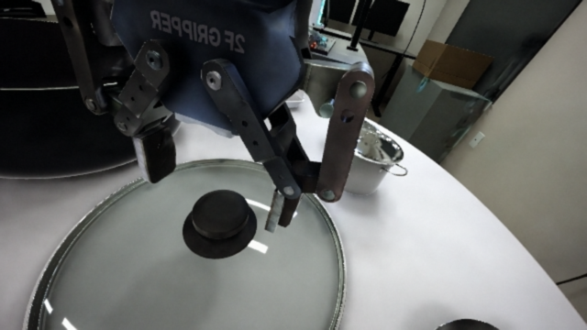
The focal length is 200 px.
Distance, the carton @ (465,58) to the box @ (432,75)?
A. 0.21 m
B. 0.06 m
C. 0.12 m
A.
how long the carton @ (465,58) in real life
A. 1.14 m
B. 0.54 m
B.
